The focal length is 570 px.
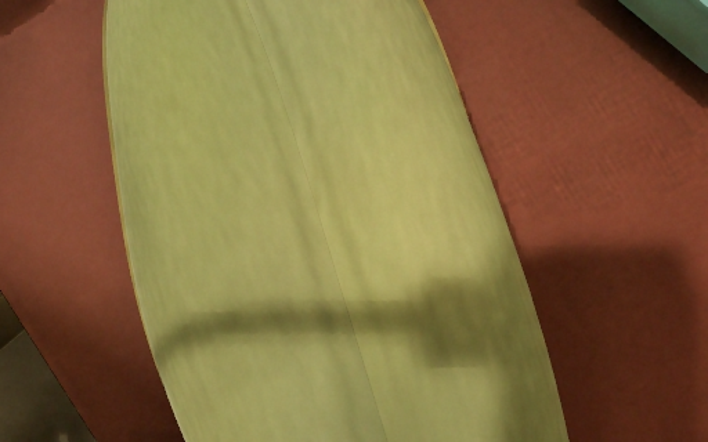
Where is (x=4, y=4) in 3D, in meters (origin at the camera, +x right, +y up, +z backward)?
(-0.111, 0.069, -0.180)

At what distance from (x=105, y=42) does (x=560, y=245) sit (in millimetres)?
144

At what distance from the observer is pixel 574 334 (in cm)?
17.9

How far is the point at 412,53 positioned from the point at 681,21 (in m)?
0.080

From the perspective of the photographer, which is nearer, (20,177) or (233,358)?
(233,358)

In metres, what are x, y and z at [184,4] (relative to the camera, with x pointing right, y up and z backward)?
(-0.037, 0.048, -0.125)

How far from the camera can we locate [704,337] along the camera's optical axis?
0.178 metres

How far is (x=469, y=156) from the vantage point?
0.420 feet

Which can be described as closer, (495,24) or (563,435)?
(563,435)

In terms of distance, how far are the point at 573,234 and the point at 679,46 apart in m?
0.063

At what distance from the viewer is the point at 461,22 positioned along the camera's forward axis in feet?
0.580

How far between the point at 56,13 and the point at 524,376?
17.4 centimetres

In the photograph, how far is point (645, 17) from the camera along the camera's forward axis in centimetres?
16.8

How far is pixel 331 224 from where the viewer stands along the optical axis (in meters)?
0.117

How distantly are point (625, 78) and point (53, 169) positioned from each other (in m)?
0.183

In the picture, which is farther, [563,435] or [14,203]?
[14,203]

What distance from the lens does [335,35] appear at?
12.5cm

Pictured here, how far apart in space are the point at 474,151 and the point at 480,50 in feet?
0.196

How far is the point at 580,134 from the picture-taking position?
0.177 meters

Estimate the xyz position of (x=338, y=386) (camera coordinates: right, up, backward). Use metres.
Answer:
(-0.003, -0.032, -0.108)

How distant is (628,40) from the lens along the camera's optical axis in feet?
0.576
